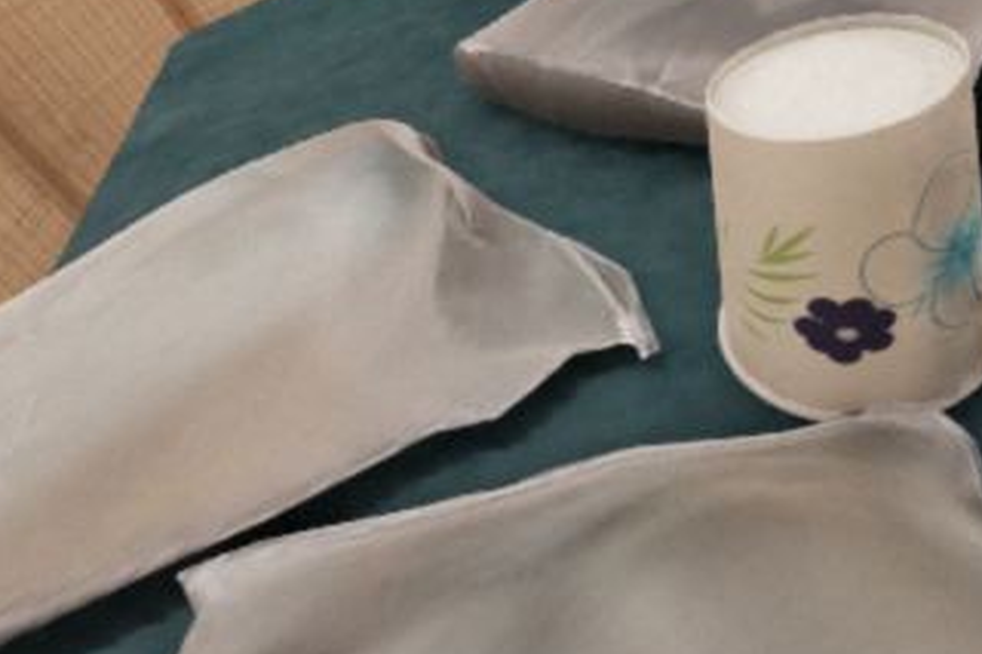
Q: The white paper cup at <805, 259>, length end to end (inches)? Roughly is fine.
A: 4 inches
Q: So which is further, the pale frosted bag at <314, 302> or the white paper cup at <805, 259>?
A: The pale frosted bag
